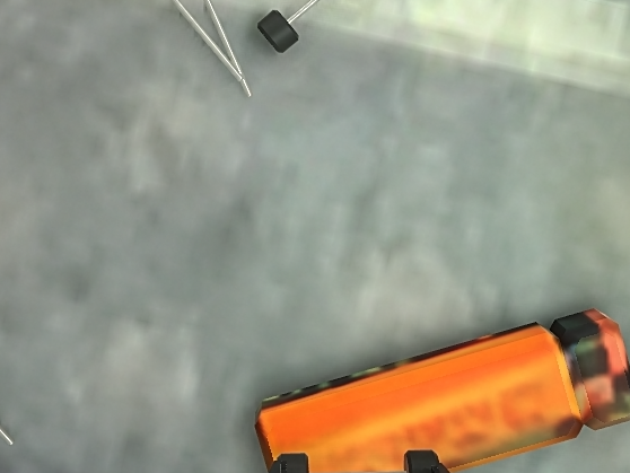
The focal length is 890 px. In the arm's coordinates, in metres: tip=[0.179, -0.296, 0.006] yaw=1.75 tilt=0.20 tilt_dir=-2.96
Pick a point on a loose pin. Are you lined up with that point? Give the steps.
Loose pin: at (5, 435)
Spot straight below the gripper: (346, 420)
Offset right in the picture ≈ -0.077 m
Offset up in the picture ≈ -0.007 m
Picture right, in the arm's axes = (cos(yaw), sin(yaw)) = (cos(1.75), sin(1.75)) = (-0.178, 0.984)
Picture up, in the arm's axes = (-sin(yaw), cos(yaw)) = (-0.984, -0.178)
Move = offset right × picture right + offset up × picture up = -0.077 × (-0.178, 0.984) + (-0.007) × (-0.984, -0.178) = (0.021, -0.075) m
New position = tip + move = (0.179, -0.296) + (0.021, -0.075) = (0.200, -0.371) m
Length of the move = √(0.021² + (-0.075)²) = 0.078 m
Lined up (within 0.02 m)? 0.078 ≥ 0.02, so no
